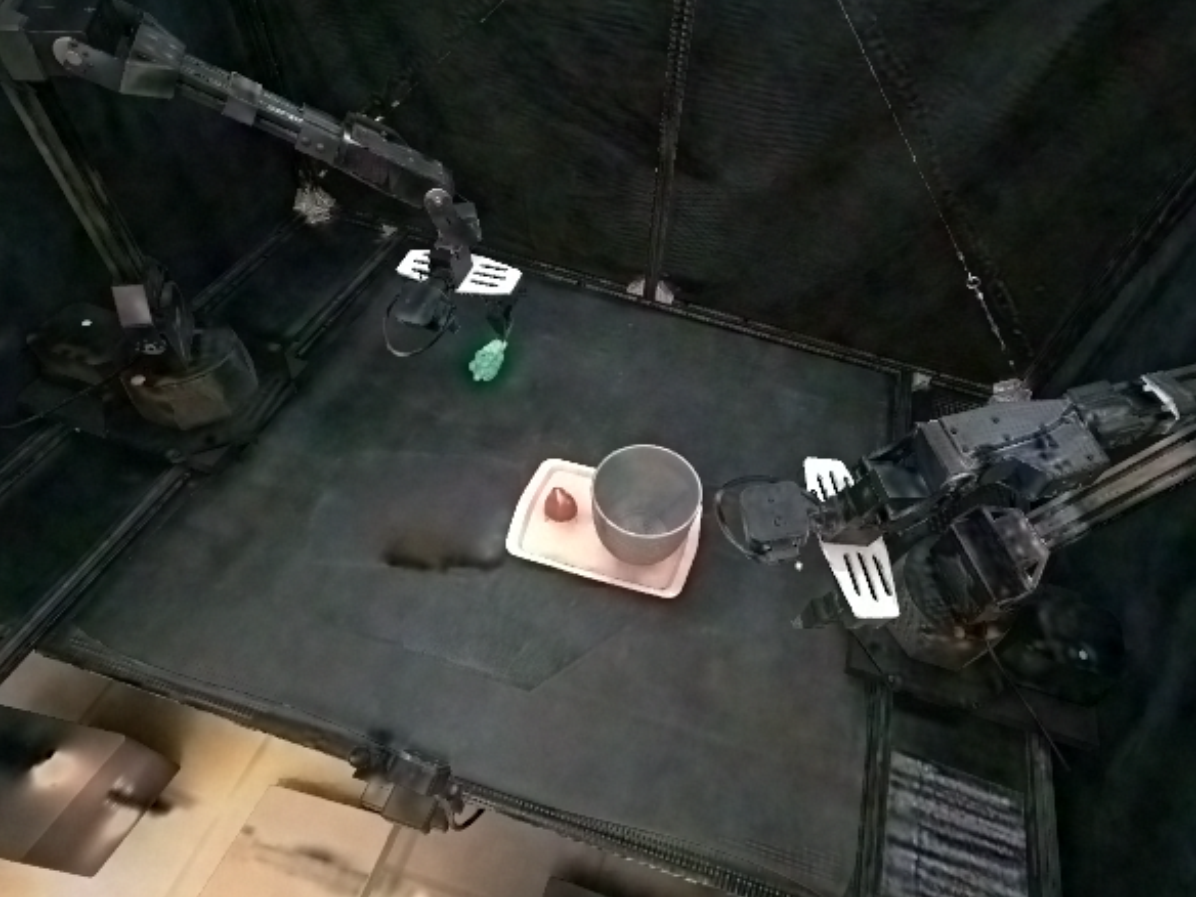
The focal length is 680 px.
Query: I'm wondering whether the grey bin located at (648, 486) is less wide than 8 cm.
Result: nope
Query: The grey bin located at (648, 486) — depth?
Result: 84.3 cm
